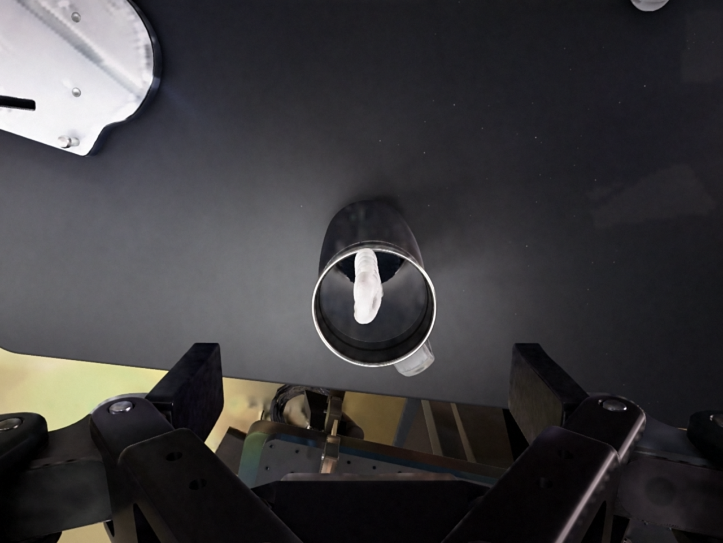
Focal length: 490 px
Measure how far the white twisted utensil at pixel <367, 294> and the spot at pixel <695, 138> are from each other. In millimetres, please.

~494 mm

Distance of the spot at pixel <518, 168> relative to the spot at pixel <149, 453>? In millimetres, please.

~511 mm

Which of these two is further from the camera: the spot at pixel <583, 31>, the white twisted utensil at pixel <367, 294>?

the spot at pixel <583, 31>

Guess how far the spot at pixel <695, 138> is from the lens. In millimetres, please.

~517 mm

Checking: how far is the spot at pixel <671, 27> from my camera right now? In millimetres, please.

~490 mm

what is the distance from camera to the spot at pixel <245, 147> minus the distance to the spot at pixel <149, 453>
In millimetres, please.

~443 mm

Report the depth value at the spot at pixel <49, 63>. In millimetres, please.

~478 mm

